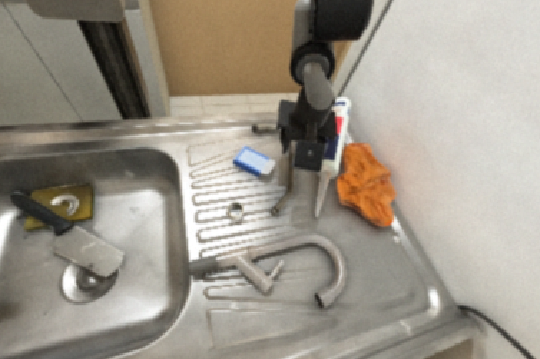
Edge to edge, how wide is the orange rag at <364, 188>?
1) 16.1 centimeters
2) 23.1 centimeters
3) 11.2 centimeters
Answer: 3
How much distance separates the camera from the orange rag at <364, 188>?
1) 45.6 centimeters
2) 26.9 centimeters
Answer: 1
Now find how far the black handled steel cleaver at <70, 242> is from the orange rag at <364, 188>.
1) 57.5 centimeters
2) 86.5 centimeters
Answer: 1
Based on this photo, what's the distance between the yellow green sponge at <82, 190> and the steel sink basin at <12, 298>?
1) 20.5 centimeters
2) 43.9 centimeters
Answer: 1
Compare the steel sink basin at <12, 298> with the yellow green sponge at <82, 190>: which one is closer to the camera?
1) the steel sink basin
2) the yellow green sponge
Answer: 1
